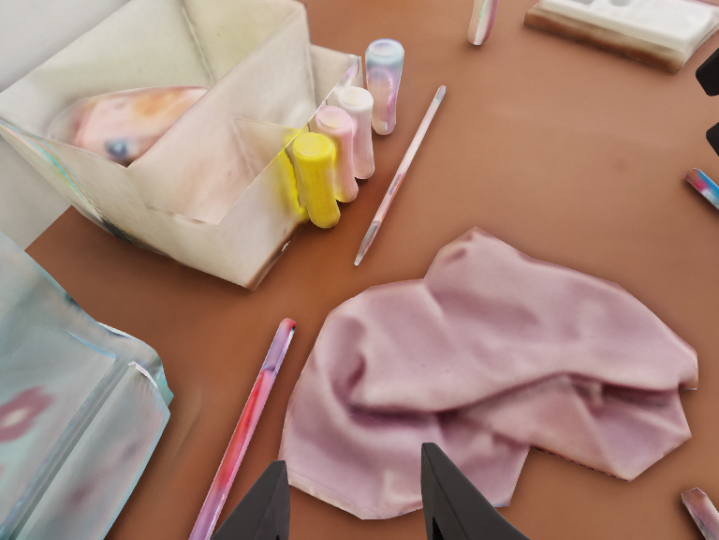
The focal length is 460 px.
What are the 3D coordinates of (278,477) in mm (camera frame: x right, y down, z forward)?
(-17, 42, 95)

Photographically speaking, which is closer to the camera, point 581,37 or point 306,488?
point 306,488

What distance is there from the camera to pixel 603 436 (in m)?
0.216

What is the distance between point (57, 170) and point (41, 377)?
0.150m

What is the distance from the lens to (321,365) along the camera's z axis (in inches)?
9.52

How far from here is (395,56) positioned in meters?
0.292

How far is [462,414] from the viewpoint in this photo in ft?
0.746

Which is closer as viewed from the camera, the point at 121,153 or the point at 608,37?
the point at 121,153

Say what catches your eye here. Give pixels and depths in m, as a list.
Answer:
- purple red pen [220, 496]: 0.219 m
- dusty pink cloth [464, 346]: 0.245 m
- standing marker [482, 8]: 0.368 m

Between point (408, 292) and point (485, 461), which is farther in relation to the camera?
point (408, 292)

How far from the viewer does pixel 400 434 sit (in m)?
0.220

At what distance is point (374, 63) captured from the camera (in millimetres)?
296

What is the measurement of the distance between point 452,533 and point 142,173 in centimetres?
21.6

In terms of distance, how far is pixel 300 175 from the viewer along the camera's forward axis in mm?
284

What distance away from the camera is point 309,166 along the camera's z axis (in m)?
0.252

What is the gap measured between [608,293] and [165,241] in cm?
25.2

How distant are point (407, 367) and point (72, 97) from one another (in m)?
0.270

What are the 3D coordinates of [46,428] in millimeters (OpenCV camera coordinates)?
(-111, 56, 165)
